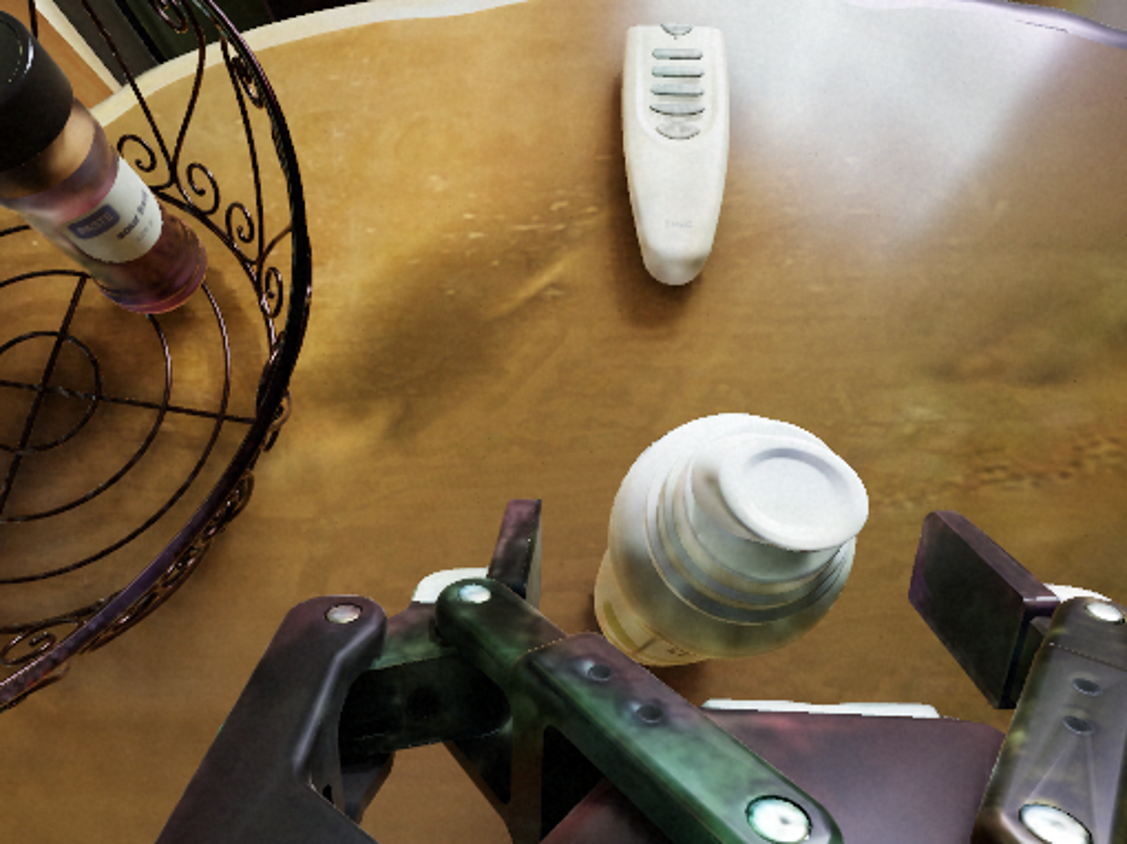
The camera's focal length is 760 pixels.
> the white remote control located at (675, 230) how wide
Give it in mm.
In reality, the white remote control located at (675, 230) is 46 mm wide.
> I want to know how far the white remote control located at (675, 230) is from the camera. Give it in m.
From the lens, the white remote control located at (675, 230) is about 0.336 m away.
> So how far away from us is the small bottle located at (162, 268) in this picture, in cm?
From the lens, the small bottle located at (162, 268) is about 31.5 cm away.
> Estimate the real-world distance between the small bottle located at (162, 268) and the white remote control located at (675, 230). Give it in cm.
Measured in 3D, the distance from the small bottle located at (162, 268) to the white remote control located at (675, 230) is 21.6 cm.
